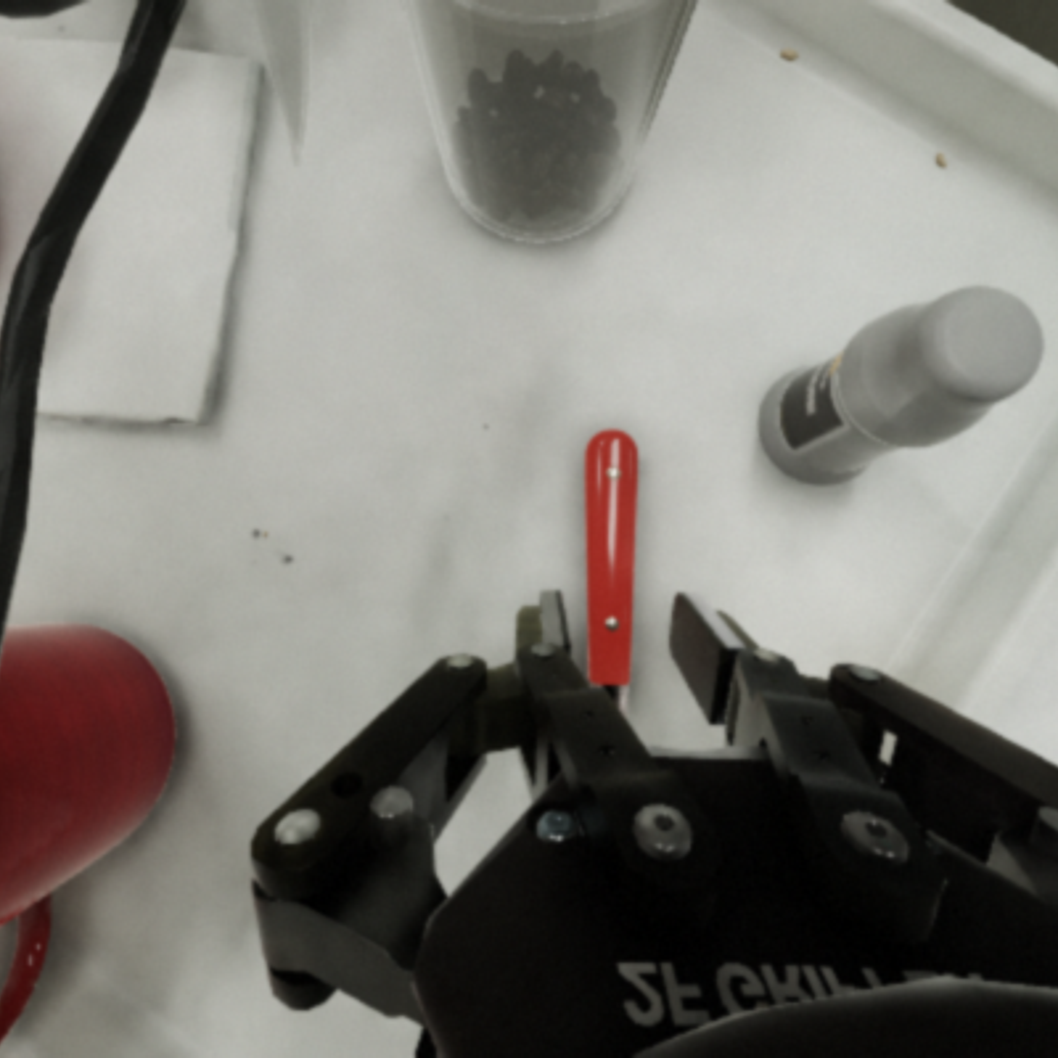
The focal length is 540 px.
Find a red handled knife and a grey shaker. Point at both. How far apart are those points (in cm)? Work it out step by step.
Red handled knife: at (614, 649), depth ≈ 17.6 cm
Grey shaker: at (913, 403), depth ≈ 13.4 cm
Difference across the image ≈ 9.7 cm
Depth difference = 17.6 - 13.4 = 4.2 cm
Straight-line distance = sqrt(difference across the image^2 + depth difference^2) = sqrt(9.7^2 + 4.2^2) = 10.6 cm
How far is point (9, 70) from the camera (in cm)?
20.5
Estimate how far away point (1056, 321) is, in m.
0.20
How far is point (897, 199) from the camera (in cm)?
20.2
